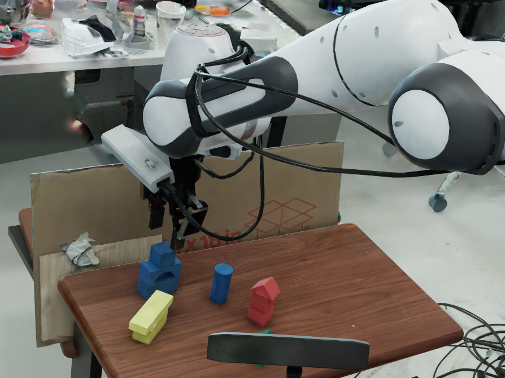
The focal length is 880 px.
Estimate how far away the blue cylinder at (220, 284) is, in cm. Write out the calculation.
Physical size ≈ 6.7 cm
Opposite edges: (217, 304), (224, 264)
Size in the image = √((224 − 217)² + (304 − 264)²) = 41 px
Distance from the camera = focal length × physical size ÷ size in the image = 880 × 6.7 ÷ 41 = 143.8 cm
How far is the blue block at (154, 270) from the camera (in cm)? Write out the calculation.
Physical size ≈ 7.2 cm
Opposite edges: (138, 276), (181, 262)
Size in the image = √((181 − 138)² + (276 − 262)²) = 45 px
Distance from the camera = focal length × physical size ÷ size in the image = 880 × 7.2 ÷ 45 = 140.8 cm
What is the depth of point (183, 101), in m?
1.077
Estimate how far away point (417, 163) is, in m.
0.869
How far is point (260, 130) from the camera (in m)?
1.186
